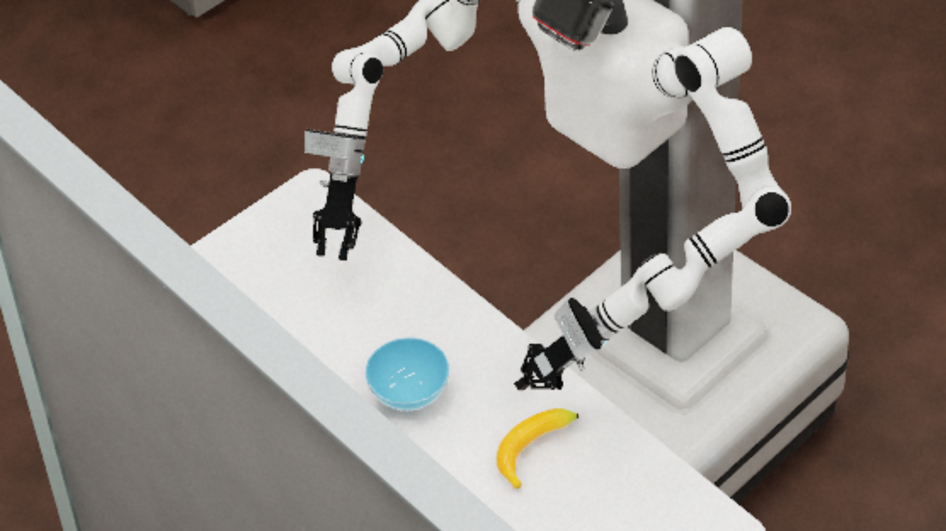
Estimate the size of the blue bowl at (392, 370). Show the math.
Real size ≈ 14.5 cm
Edge pixels: (366, 373), (448, 373)
Apparent size = 448 - 366 = 82 px
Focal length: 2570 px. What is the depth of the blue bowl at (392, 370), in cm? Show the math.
Distance = focal length × real size / apparent size = 2570 × 14.5 / 82 = 454.5 cm
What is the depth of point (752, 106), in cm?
600.7
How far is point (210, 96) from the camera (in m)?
6.155
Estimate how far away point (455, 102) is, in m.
6.082
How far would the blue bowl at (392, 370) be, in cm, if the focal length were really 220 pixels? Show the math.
Distance = focal length × real size / apparent size = 220 × 14.5 / 82 = 38.9 cm
